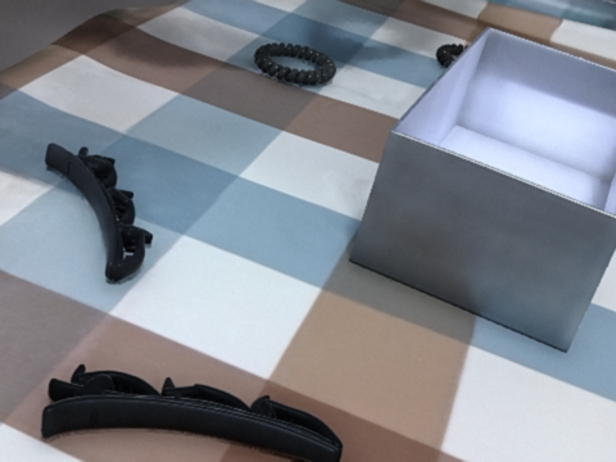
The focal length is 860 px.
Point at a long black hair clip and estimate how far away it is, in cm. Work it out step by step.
Position in the image: (267, 425)
Edge pixels: (51, 400), (325, 424)
Span in the image = √((325 - 51)² + (424 - 400)²) = 275 px
Actual span ≈ 8.7 cm
Distance = focal length × actual span / span in the image = 860 × 8.7 / 275 = 27.2 cm
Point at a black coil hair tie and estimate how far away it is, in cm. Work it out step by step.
Position in the image: (259, 58)
Edge pixels: (254, 57), (336, 71)
Span in the image = √((336 - 254)² + (71 - 57)²) = 83 px
Actual span ≈ 5.3 cm
Distance = focal length × actual span / span in the image = 860 × 5.3 / 83 = 54.9 cm
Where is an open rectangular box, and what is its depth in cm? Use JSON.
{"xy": [494, 145], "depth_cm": 51.3}
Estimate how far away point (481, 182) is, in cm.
34.1
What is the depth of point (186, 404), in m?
0.272
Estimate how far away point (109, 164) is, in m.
0.394
